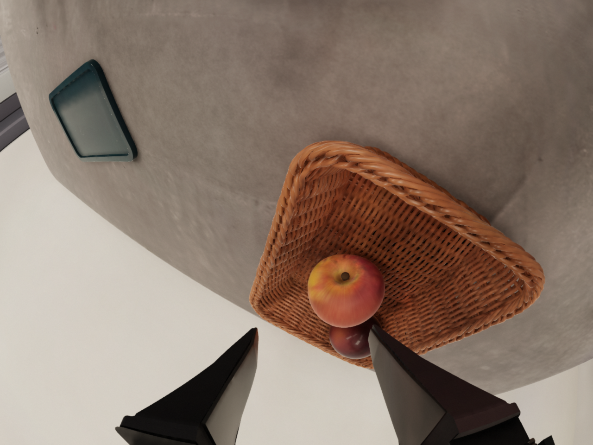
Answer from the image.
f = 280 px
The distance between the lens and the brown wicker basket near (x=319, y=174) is 18.0 cm.
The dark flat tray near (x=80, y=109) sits 34.0 cm from the camera.
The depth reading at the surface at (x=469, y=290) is 20.6 cm.
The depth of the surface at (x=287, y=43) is 17.1 cm.
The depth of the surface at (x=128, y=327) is 50.5 cm.
